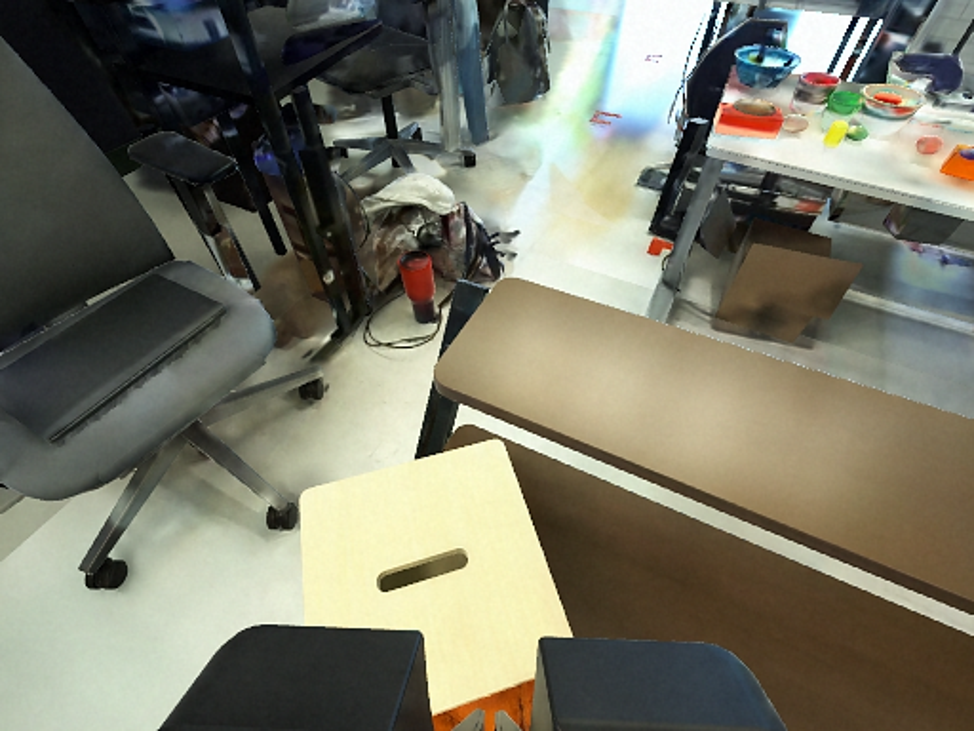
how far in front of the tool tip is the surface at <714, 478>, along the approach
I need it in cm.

18.4

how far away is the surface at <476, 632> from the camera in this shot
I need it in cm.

26.8

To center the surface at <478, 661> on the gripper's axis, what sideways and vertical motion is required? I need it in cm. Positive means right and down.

(-1.0, 8.8)

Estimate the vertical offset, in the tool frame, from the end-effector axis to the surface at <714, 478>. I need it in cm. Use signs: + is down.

1.2

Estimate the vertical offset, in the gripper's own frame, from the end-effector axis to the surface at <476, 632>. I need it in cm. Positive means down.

8.0

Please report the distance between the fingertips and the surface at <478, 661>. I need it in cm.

14.1

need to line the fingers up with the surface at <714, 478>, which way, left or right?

right

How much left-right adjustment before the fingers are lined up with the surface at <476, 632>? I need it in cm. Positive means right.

-1.1

